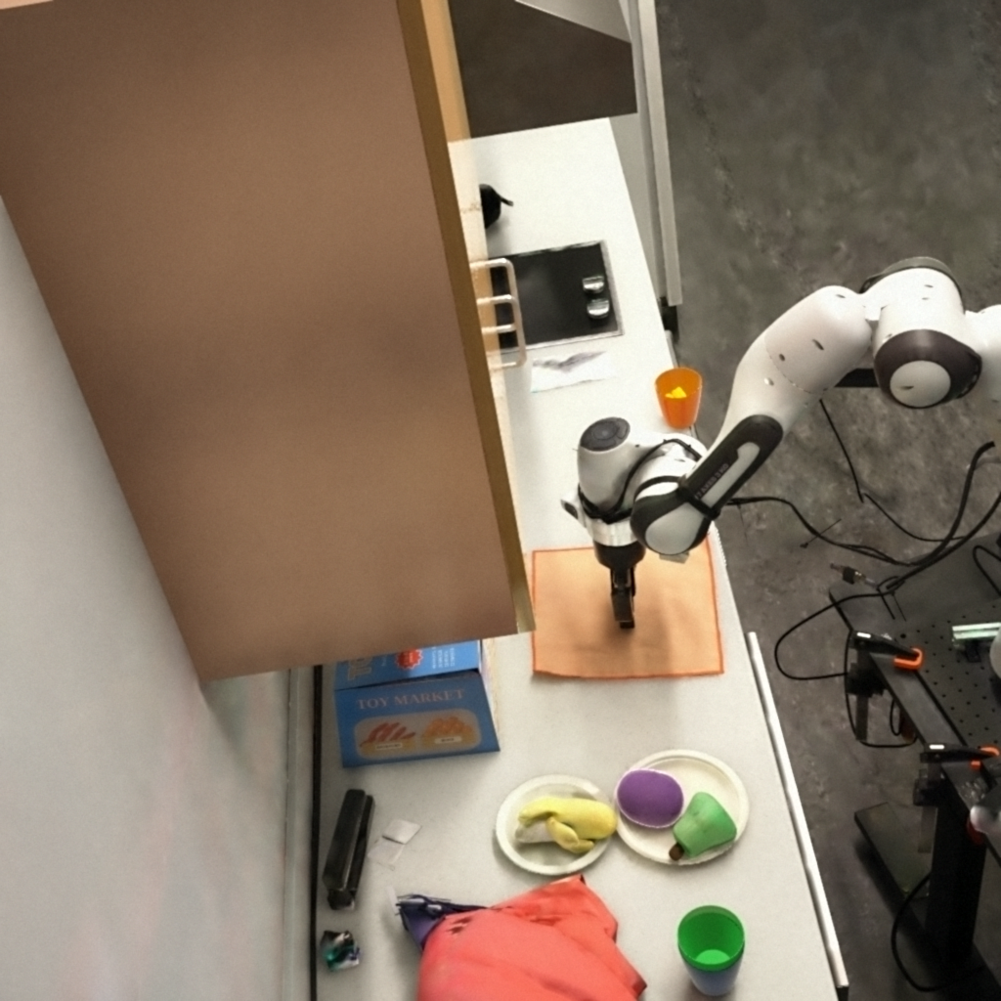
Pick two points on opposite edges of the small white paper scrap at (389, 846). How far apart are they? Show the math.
Real span ≈ 7.0 cm
Edge pixels: (379, 863), (406, 821)
Span in the image = sqrt((406 - 379)^2 + (863 - 821)^2) = 50 px
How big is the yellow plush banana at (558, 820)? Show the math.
Real span ≈ 12.5 cm
Edge pixels: (519, 813), (613, 832)
Span in the image = sqrt((613 - 519)^2 + (832 - 813)^2) = 96 px
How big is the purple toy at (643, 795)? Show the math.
Real span ≈ 8.9 cm
Edge pixels: (617, 789), (684, 806)
Span in the image = sqrt((684 - 617)^2 + (806 - 789)^2) = 69 px
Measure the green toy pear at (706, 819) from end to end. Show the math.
Real span ≈ 7.5 cm
Edge pixels: (673, 834), (726, 811)
Span in the image = sqrt((726 - 673)^2 + (834 - 811)^2) = 58 px
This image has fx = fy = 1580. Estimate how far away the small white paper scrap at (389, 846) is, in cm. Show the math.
Distance = focal length * real span / span in the image = 1580 * 7.0 / 50 = 221.2 cm
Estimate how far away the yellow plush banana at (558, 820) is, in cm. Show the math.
Distance = focal length * real span / span in the image = 1580 * 12.5 / 96 = 205.7 cm
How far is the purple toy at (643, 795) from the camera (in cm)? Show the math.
Distance = focal length * real span / span in the image = 1580 * 8.9 / 69 = 203.8 cm
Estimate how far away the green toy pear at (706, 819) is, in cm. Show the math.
Distance = focal length * real span / span in the image = 1580 * 7.5 / 58 = 204.3 cm
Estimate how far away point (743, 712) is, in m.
2.193
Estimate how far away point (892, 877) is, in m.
2.876
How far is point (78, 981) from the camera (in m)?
1.181
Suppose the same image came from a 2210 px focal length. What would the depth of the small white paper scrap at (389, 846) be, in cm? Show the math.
Distance = focal length * real span / span in the image = 2210 * 7.0 / 50 = 309.4 cm
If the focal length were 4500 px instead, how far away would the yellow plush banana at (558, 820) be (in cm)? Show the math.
Distance = focal length * real span / span in the image = 4500 * 12.5 / 96 = 585.9 cm
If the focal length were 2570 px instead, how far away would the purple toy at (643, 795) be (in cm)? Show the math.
Distance = focal length * real span / span in the image = 2570 * 8.9 / 69 = 331.5 cm
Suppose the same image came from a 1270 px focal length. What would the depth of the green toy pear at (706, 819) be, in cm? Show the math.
Distance = focal length * real span / span in the image = 1270 * 7.5 / 58 = 164.2 cm
